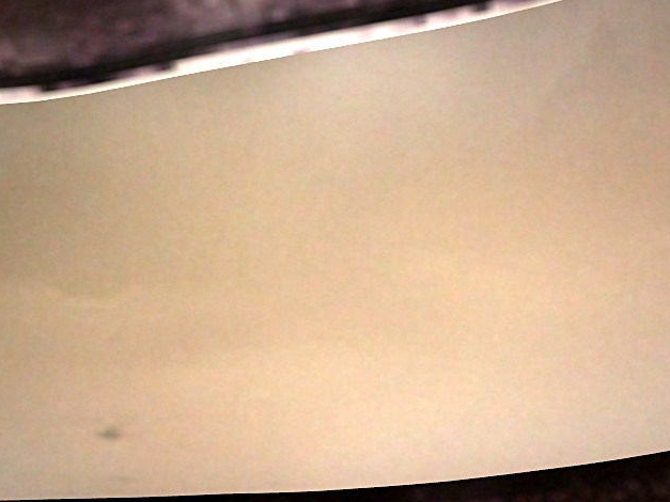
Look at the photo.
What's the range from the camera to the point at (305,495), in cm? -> The distance from the camera to the point at (305,495) is 24.8 cm.
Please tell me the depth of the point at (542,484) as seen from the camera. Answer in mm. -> Along the camera's viewing axis, the point at (542,484) is 241 mm out.
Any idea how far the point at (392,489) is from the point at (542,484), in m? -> The distance of the point at (392,489) from the point at (542,484) is about 0.034 m.
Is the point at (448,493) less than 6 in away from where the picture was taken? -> No
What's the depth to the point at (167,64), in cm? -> The range from the camera to the point at (167,64) is 16.7 cm.
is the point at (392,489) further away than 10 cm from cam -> Yes
